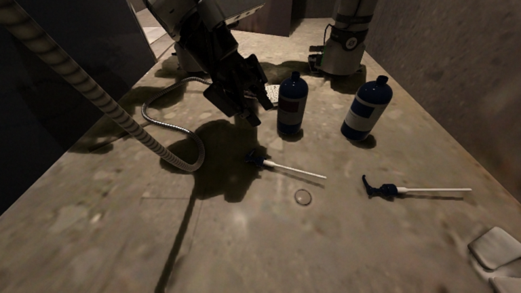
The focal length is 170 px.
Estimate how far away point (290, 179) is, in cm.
38.3
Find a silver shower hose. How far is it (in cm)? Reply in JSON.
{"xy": [62, 65], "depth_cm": 11.4}
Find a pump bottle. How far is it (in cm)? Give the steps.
Location: (359, 113)
Opposite edges: (353, 98), (380, 115)
Size in pixels = sqrt((380 - 353)^2 + (115 - 98)^2) = 32 px
Physical size: about 7.2 cm
Depth = focal length * physical size / size in pixels = 170 * 7.2 / 32 = 38.2 cm
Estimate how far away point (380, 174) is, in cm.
38.5
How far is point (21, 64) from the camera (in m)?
0.37
